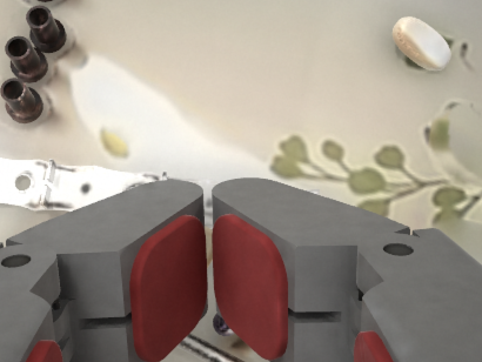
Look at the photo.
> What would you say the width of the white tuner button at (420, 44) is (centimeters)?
1.2 centimeters or so.
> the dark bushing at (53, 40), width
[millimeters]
Something like 11 millimeters.
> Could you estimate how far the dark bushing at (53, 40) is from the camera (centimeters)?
It's about 21.7 centimeters away.
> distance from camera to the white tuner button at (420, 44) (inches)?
That's 8.4 inches.
